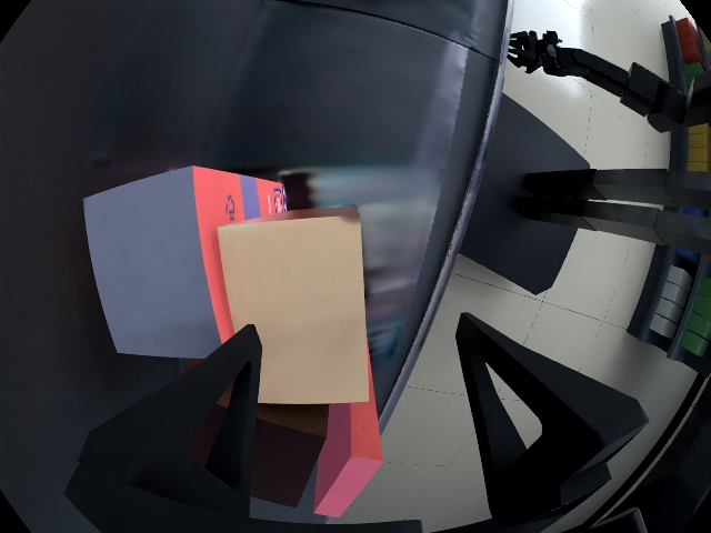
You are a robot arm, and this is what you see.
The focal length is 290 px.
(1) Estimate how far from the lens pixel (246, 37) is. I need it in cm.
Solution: The depth is 26.3 centimetres.
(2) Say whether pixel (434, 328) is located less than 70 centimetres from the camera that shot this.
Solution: no
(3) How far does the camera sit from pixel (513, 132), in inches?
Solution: It's roughly 33.0 inches from the lens.
